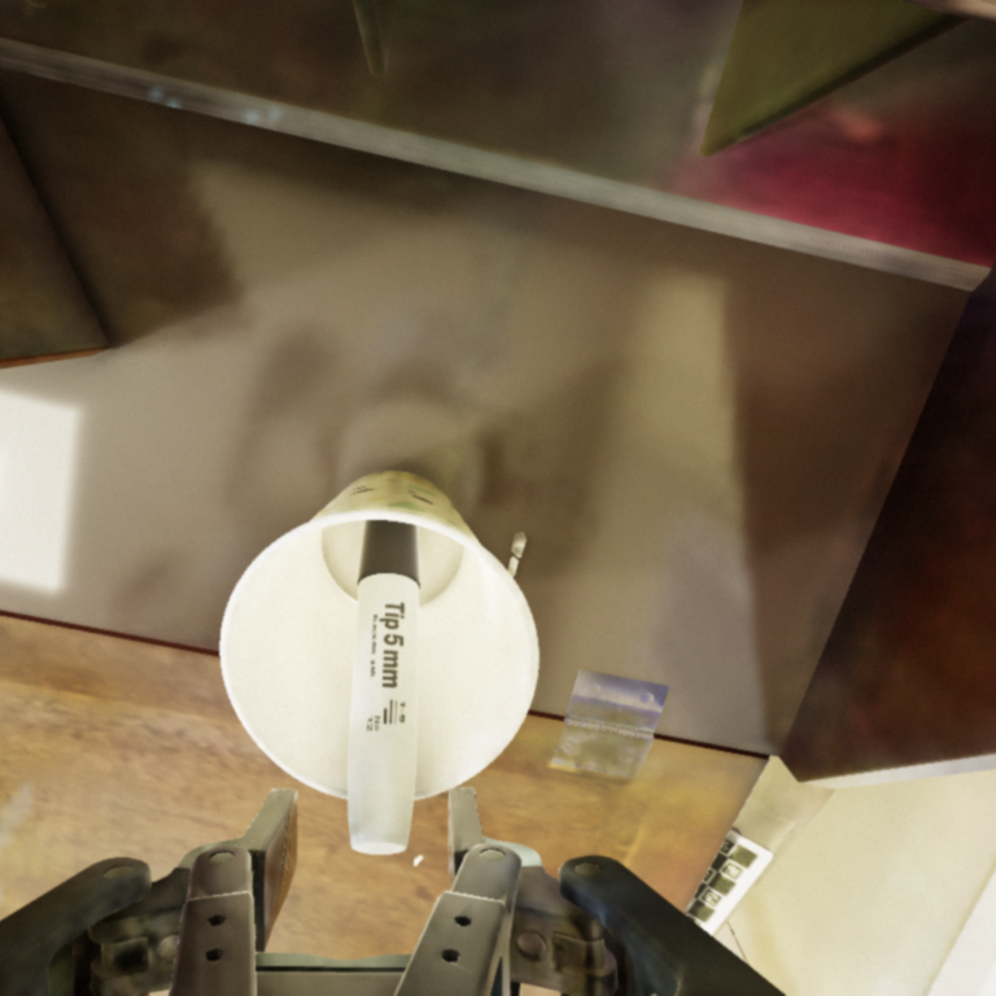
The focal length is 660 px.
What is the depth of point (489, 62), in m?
0.235
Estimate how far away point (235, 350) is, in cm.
26.8
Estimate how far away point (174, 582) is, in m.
0.297
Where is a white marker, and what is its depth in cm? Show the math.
Location: (392, 651)
Edge pixels: (379, 854), (386, 573)
Size in pixels = √((386 − 379)² + (854 − 573)²) = 281 px
True size ≈ 8.6 cm
Distance from the camera = focal length × true size / size in pixels = 660 × 8.6 / 281 = 20.2 cm
